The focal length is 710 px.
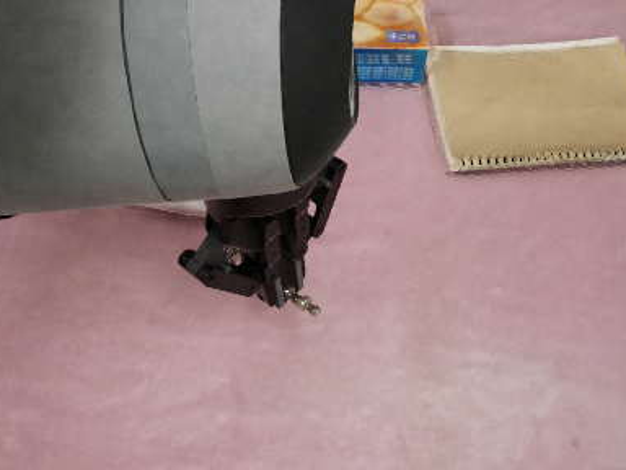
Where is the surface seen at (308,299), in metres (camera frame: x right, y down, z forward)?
(-0.003, 0.046, 0.508)

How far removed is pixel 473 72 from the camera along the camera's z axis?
716 millimetres

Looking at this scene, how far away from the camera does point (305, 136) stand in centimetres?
22.9

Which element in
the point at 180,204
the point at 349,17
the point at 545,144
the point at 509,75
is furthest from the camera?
the point at 509,75

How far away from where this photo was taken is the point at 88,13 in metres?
0.212

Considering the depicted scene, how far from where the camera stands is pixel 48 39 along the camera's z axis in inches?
8.36

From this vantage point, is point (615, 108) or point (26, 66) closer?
point (26, 66)

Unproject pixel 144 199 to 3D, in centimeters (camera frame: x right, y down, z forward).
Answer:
(-5.8, -1.2, 24.9)

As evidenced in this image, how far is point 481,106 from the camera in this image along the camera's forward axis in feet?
2.268

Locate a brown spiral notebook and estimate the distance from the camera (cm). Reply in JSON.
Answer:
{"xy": [524, 123], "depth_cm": 68.2}

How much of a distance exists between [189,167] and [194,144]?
0.010m

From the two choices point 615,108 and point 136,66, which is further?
point 615,108

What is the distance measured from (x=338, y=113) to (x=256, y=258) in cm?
23.7

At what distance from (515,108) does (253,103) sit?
530mm

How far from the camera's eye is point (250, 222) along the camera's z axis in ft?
1.404

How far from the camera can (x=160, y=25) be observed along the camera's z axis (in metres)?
0.211

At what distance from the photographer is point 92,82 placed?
0.702ft

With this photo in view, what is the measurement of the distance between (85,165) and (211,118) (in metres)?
0.044

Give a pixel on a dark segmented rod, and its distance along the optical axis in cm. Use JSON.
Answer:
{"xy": [297, 299], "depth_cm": 51.0}
